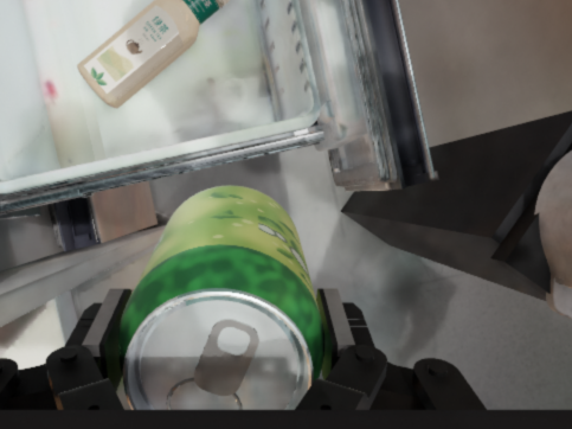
The camera sees the drink bottle located at (128,58) at a depth of sixty centimetres.
The camera sees the point at (455,376) at a depth of fifteen centimetres.
The camera sees the point at (236,93) at a depth of sixty-seven centimetres.
The camera sees the point at (74,381) at a depth of fourteen centimetres.
The camera sees the point at (108,280) at a depth of sixty-five centimetres.
